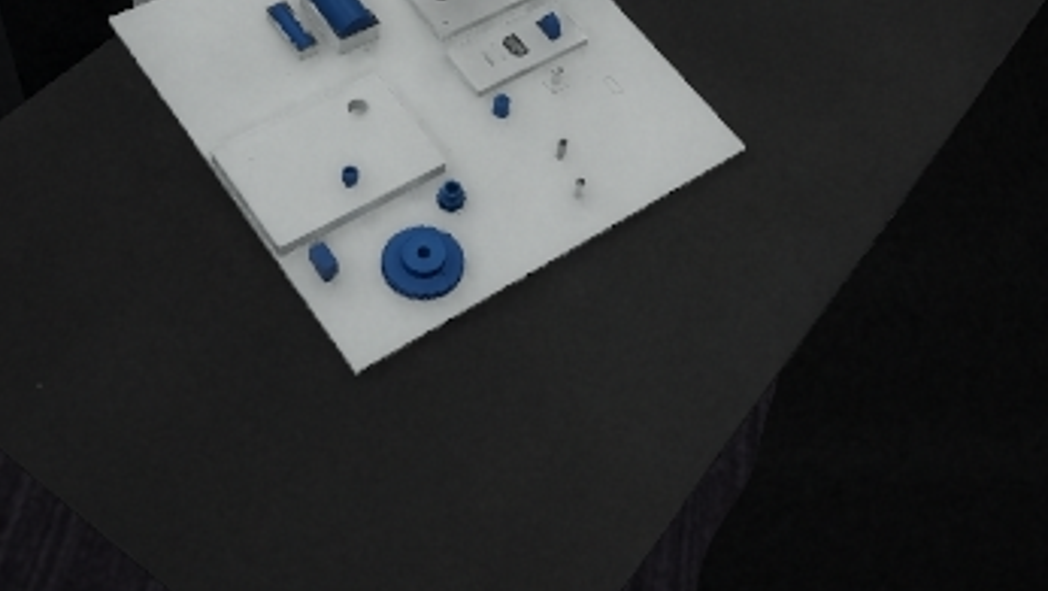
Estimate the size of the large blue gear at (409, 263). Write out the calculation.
Actual size ≈ 6.1 cm
Edge pixels: (381, 263), (463, 263)
Size in the image = 463 − 381 = 82 px
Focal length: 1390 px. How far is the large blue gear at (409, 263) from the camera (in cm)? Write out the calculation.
Distance from the camera = focal length × actual size / size in the image = 1390 × 6.1 / 82 = 103.4 cm
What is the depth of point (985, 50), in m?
1.314
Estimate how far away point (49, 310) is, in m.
0.999
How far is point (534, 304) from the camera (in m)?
1.071
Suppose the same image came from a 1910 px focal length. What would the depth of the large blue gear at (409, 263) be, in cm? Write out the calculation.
Distance from the camera = focal length × actual size / size in the image = 1910 × 6.1 / 82 = 142.1 cm
